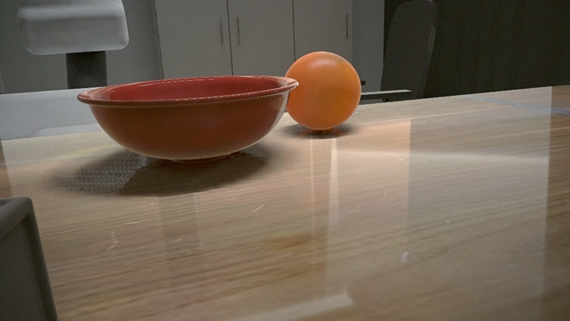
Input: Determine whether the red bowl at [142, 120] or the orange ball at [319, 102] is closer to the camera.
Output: The red bowl, it seems.
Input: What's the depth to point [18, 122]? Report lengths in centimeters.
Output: Roughly 68.9 centimetres.
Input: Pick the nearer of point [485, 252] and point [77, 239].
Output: Point [485, 252] is the nearer one.
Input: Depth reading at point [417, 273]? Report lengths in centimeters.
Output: It's about 16.0 centimetres away.
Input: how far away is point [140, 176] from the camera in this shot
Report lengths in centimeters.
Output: Its depth is about 29.2 centimetres.
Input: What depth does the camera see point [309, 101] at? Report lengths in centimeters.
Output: About 37.7 centimetres from the camera.
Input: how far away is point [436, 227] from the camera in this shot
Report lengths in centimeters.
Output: About 19.6 centimetres.
